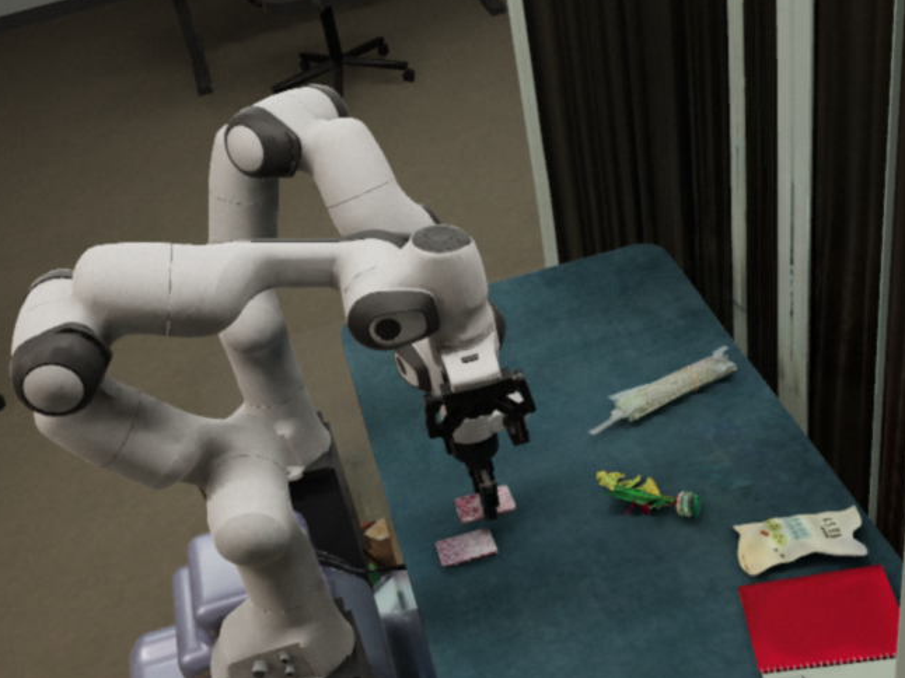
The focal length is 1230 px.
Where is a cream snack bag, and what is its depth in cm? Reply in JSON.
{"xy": [807, 537], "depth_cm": 182.7}
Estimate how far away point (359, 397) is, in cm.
237.7
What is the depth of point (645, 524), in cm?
196.8
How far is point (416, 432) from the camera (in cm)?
226.0
